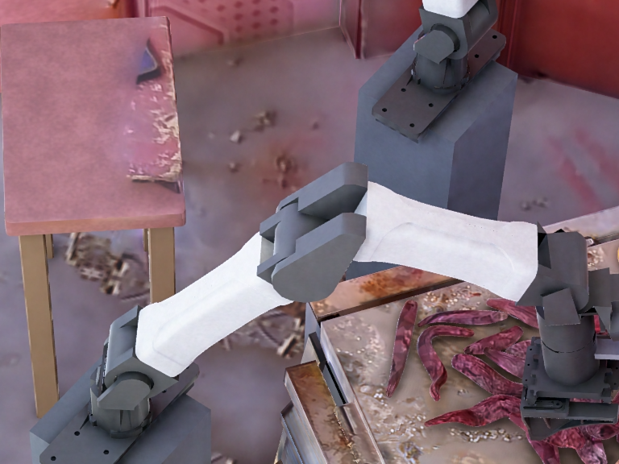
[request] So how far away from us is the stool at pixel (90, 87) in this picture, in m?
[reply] approx. 3.14 meters
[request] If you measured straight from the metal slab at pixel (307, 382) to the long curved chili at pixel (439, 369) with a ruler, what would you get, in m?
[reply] approx. 0.15 meters
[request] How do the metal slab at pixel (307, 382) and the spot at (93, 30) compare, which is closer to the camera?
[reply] the metal slab at pixel (307, 382)
